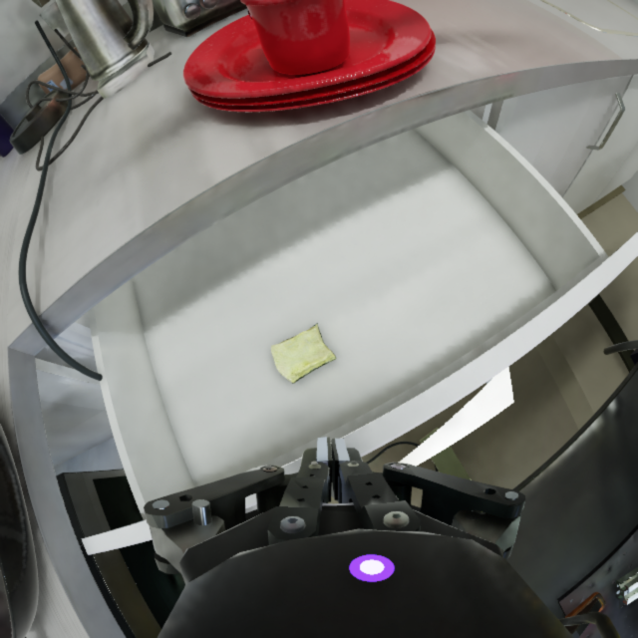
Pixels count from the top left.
**Question:** How wide is the yellow sponge @ (311, 350) where the fingers would close on it, in centimetres? Number only.
**Answer:** 6.1

**Question:** I'm wondering how far the metal jug @ (118, 44) is from the yellow sponge @ (311, 350). (in centimetres) Number only.
**Answer:** 55.6

**Question:** Estimate how far from the lens the metal jug is. (in centimetres) Number only.
**Answer:** 30.9

